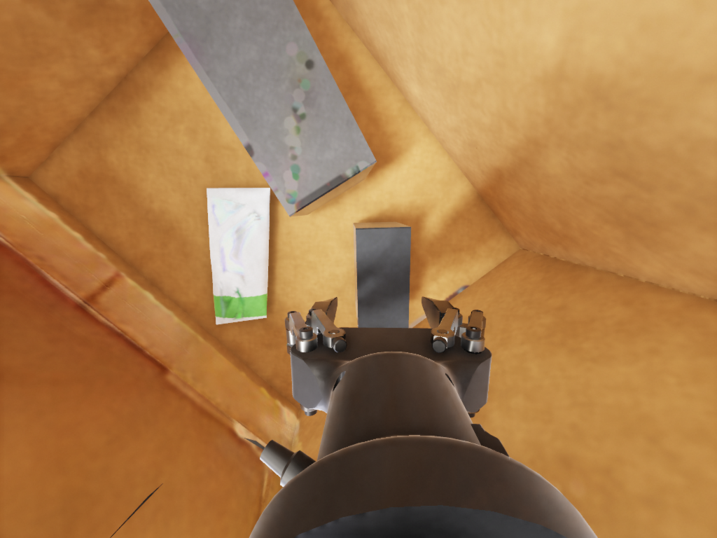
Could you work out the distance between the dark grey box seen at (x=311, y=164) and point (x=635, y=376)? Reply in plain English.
Measured in 3D, the distance from the dark grey box seen at (x=311, y=164) to point (x=635, y=376) is 0.218 meters.

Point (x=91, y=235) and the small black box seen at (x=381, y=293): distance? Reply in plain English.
Point (x=91, y=235) and the small black box seen at (x=381, y=293) are 0.303 meters apart.

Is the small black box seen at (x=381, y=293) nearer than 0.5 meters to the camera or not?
yes

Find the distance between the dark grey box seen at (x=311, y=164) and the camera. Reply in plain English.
From where the picture was taken, the dark grey box seen at (x=311, y=164) is about 0.173 meters away.

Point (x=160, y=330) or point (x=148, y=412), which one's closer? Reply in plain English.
In this photo, of point (x=148, y=412) and point (x=160, y=330), the one closer to the camera is point (x=148, y=412).

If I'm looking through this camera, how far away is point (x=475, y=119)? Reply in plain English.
The z-distance from the camera to point (x=475, y=119) is 0.194 meters.

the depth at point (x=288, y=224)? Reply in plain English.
Point (x=288, y=224) lies at roughly 0.280 meters from the camera.

